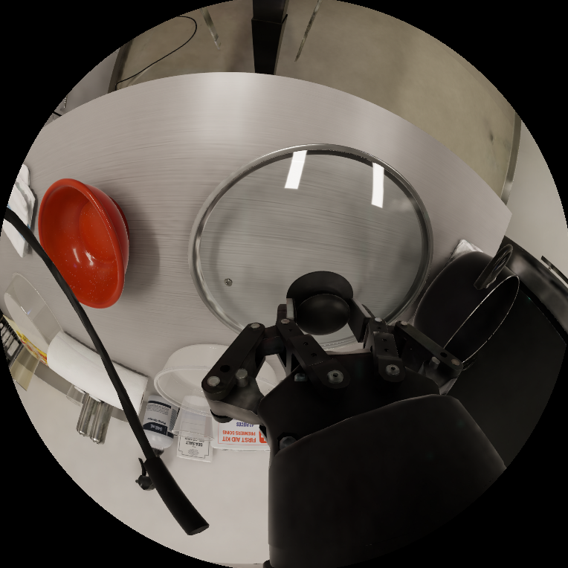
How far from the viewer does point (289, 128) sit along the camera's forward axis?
150 millimetres

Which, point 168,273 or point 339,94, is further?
point 168,273

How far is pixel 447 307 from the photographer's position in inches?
8.61

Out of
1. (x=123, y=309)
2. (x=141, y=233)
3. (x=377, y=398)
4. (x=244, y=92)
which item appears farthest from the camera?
(x=123, y=309)

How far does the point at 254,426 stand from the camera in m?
0.458

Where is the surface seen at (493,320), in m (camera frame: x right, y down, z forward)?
(0.467, 0.081, 0.261)

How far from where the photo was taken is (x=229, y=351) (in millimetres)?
93

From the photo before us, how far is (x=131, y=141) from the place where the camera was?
0.128m

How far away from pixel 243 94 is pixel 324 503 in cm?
24.9

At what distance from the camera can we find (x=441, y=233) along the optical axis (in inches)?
9.01

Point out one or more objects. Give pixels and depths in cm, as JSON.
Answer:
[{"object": "steel grinder", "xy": [106, 413], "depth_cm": 31.8}, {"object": "red bowl", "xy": [71, 216], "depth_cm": 14.1}, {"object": "black pot", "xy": [453, 307], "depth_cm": 20.9}]

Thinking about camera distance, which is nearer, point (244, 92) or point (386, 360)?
point (386, 360)

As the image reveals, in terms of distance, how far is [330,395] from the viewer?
6.5 cm

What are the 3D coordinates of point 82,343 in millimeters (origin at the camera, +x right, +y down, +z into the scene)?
(-511, 152, 302)

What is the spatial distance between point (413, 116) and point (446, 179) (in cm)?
121.5

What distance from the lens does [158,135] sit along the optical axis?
13.3cm

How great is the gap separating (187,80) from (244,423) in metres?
0.691

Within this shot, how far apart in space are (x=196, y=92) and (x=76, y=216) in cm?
21.6
